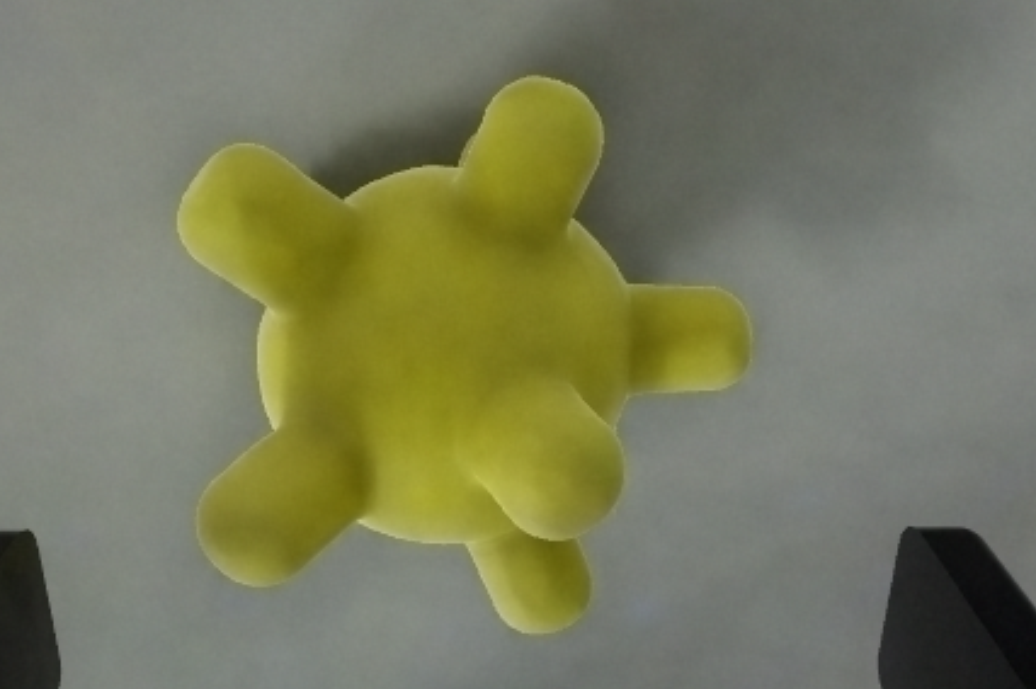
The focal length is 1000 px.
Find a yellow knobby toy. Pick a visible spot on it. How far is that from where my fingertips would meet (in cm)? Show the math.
Where the fingertips would meet: at (473, 531), depth ≈ 11.4 cm
Yellow knobby toy: at (469, 287), depth ≈ 11.1 cm
Ahead = object depth - fingertip depth = 11.1 - 11.4 = -0.3 cm
Right of the fingertips ≈ 0.0 cm
Down from the fingertips ≈ -2.8 cm
Distance = sqrt(ahead^2 + right^2 + down^2) = sqrt((-0.3)^2 + 0.0^2 + (-2.8)^2) = 2.8 cm
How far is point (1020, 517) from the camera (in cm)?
20.3
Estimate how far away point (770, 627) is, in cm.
20.4
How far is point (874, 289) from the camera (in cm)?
17.8
